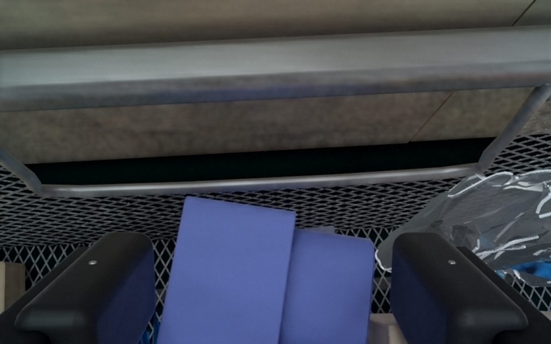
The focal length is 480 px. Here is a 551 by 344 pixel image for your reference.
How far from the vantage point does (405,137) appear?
0.149 metres

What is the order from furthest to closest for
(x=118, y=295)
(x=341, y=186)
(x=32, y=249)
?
(x=32, y=249) → (x=341, y=186) → (x=118, y=295)

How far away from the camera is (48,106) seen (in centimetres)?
7.9

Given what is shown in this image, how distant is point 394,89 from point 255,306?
0.044m

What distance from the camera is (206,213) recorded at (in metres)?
0.087

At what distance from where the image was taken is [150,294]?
0.089 metres

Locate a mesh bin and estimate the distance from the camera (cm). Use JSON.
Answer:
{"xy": [500, 50], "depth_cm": 7.7}

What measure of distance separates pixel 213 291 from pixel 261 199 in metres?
0.041

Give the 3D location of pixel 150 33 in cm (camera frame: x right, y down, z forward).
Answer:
(-2.1, -2.4, 8.2)

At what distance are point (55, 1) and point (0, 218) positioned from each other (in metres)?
0.102

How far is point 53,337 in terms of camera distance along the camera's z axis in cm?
6.0

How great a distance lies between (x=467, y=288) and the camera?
0.217ft

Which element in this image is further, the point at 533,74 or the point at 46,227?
the point at 46,227

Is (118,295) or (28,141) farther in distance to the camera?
(28,141)

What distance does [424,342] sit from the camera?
71 mm

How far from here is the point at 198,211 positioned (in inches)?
3.42

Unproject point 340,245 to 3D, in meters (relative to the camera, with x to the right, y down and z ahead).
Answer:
(0.012, 0.014, 0.089)
